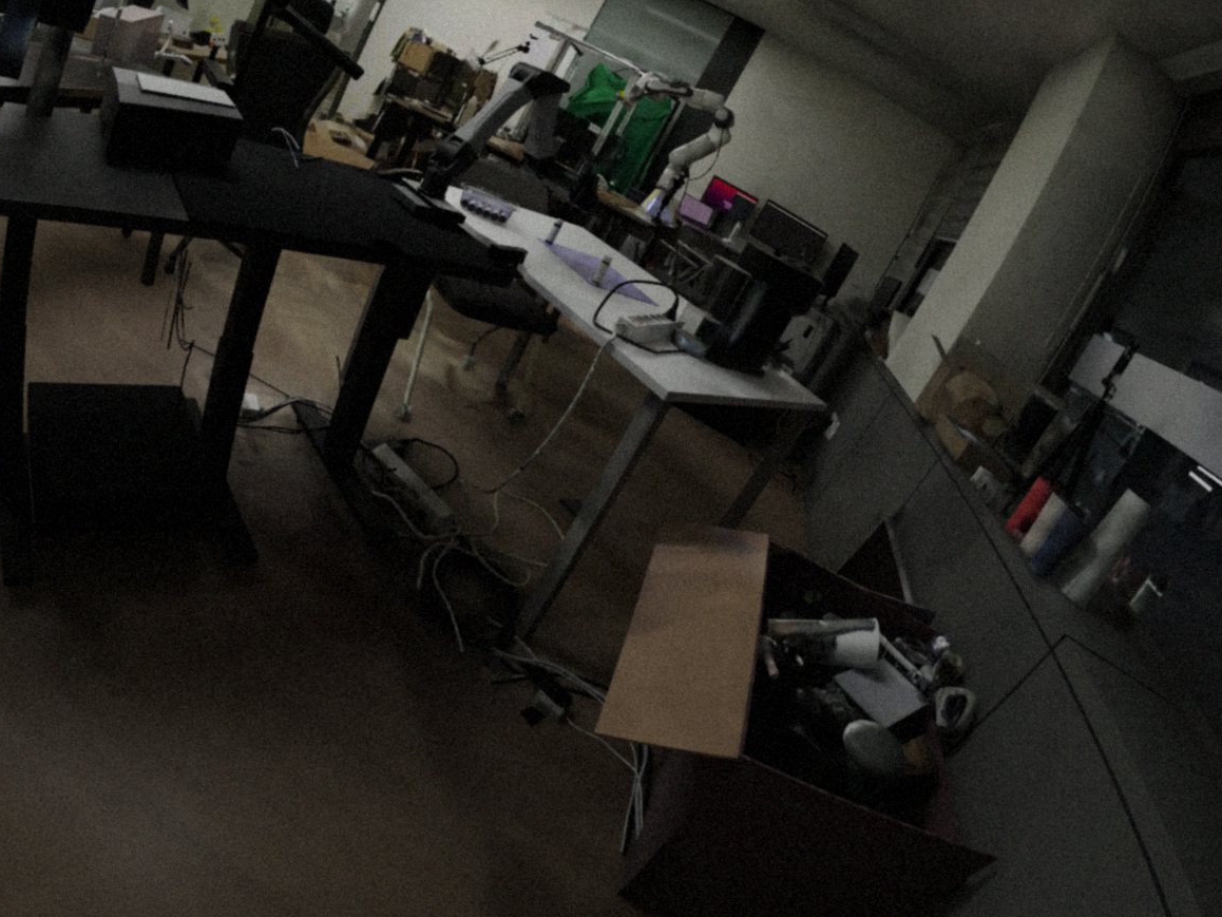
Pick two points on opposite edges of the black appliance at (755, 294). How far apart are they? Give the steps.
Real size ≈ 30.0 cm
Opposite edges: (719, 365), (775, 255)
Size in pixels = sqrt((775 - 719)^2 + (365 - 255)^2) = 123 px
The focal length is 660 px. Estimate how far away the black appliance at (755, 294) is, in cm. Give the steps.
Distance = focal length * real size / size in pixels = 660 * 30.0 / 123 = 161.0 cm
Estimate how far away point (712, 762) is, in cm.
91.5
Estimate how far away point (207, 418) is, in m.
1.33
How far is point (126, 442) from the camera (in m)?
1.19
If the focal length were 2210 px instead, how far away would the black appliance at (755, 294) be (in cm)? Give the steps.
Distance = focal length * real size / size in pixels = 2210 * 30.0 / 123 = 539.0 cm
